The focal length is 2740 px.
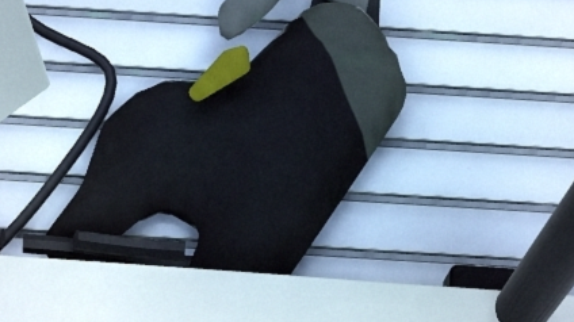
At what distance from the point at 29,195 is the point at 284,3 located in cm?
17.1

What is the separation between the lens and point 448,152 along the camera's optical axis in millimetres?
1430

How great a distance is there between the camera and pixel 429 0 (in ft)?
4.767

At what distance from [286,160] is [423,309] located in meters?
0.137

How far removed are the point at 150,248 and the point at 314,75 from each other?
12.8cm

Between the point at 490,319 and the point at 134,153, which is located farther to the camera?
the point at 134,153

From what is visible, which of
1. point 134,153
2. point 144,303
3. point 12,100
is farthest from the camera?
point 134,153

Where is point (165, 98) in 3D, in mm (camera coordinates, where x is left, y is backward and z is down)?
(62, -1402, -32)

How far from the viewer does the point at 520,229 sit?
1.422m

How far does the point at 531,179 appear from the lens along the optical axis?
1.430 m

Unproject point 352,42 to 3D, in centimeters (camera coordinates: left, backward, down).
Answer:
(-3.4, -141.4, -6.1)

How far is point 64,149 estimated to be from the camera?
4.639ft

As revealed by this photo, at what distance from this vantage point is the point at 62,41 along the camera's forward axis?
1.425 m

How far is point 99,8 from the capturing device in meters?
1.437

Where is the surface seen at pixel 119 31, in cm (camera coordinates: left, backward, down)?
(8.8, -143.4, -6.8)

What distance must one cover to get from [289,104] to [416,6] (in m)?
0.099

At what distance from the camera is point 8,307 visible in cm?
128.4

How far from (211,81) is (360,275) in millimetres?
127

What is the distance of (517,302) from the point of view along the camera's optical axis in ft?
4.120

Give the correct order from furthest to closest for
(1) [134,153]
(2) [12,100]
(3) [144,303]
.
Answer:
1. (1) [134,153]
2. (3) [144,303]
3. (2) [12,100]

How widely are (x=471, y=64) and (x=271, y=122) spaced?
11.9cm

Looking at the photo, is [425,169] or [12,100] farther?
[425,169]

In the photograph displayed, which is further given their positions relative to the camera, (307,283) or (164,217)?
(164,217)
